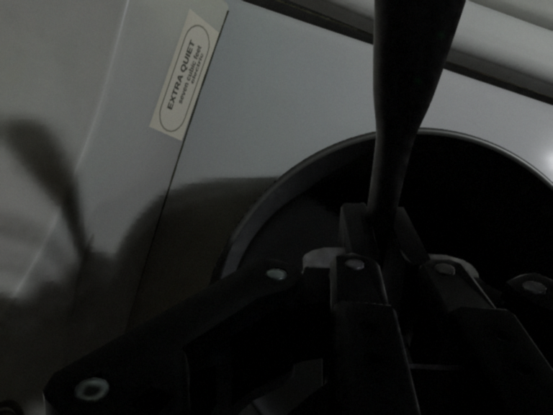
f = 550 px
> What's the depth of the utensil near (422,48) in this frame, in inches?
It's roughly 4.7 in from the lens.
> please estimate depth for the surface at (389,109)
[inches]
The depth is 5.1 in.
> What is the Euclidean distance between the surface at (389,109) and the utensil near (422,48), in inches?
About 0.6 in.
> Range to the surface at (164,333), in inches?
3.8 in or so.
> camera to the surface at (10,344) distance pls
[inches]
Its depth is about 10.7 in.
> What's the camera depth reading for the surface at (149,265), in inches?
The depth is 13.6 in.
